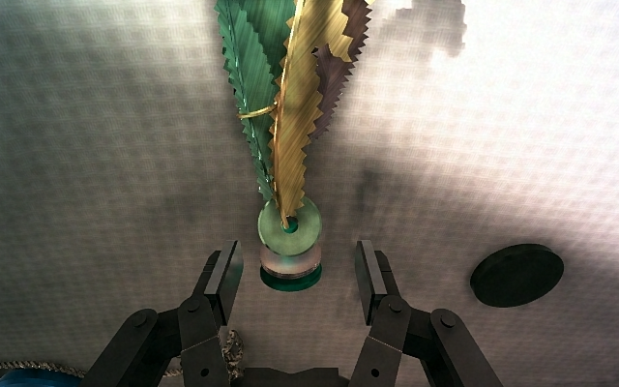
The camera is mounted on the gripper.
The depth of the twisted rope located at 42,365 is 0.25 metres.
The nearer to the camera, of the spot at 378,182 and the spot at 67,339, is the spot at 378,182.
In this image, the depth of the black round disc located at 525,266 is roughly 0.18 metres.
